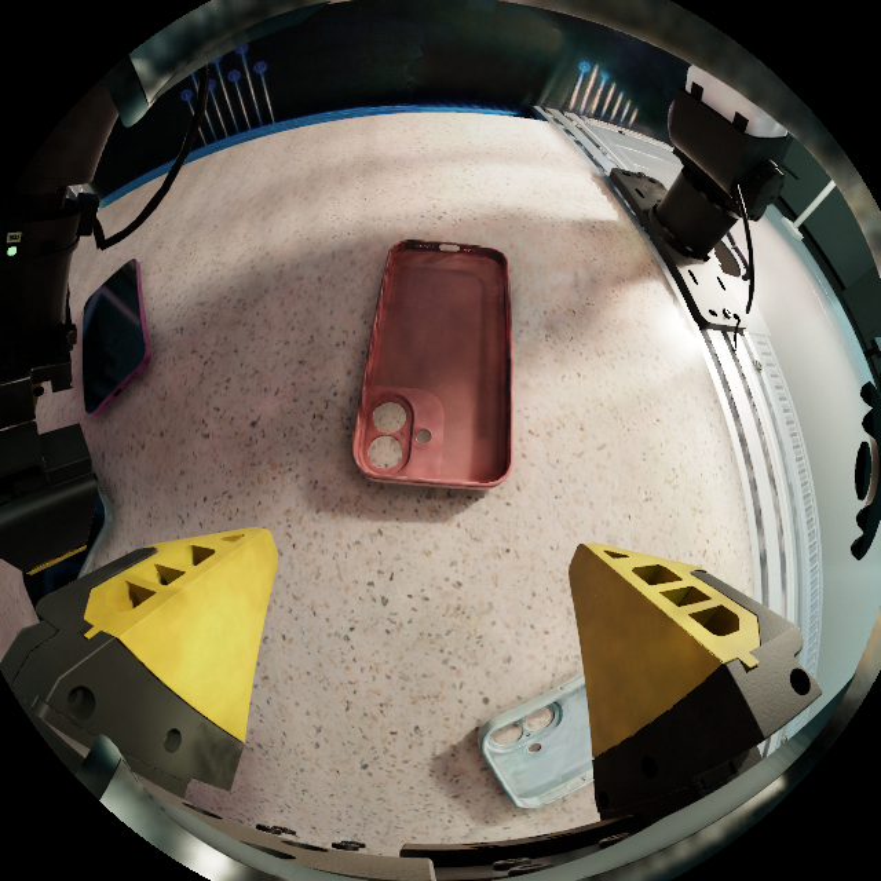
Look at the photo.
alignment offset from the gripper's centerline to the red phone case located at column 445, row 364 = Right by 0.008m and up by 0.033m
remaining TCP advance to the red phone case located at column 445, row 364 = 0.103m
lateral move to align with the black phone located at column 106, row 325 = Left by 0.257m
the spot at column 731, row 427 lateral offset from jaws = Right by 0.210m
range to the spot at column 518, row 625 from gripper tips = 0.081m
